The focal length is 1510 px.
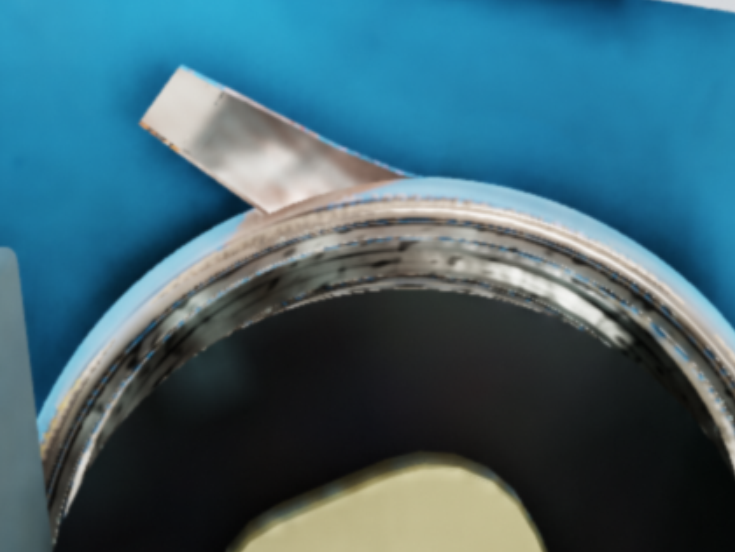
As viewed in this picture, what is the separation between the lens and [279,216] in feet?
0.257

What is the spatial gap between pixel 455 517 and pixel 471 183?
2.2 cm

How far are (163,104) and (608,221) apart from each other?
0.028 m

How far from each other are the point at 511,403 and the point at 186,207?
2.8 cm

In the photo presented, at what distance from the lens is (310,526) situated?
0.065 metres

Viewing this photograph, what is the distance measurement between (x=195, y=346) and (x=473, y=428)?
0.021 m

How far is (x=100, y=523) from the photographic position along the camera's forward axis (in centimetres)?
6.8

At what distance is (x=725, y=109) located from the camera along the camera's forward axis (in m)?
0.088

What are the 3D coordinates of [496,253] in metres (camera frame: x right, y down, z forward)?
(0.007, -0.001, 0.083)

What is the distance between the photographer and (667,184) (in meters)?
0.088

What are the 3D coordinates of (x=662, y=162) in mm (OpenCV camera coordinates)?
(17, -7, 88)

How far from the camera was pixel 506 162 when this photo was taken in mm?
88

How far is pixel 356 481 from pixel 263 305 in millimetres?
19

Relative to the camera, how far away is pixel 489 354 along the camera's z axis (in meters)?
0.068

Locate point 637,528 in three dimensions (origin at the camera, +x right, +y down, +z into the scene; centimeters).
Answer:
(1.2, 1.1, 6.8)

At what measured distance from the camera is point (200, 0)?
0.087m

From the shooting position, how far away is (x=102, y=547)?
0.068 meters
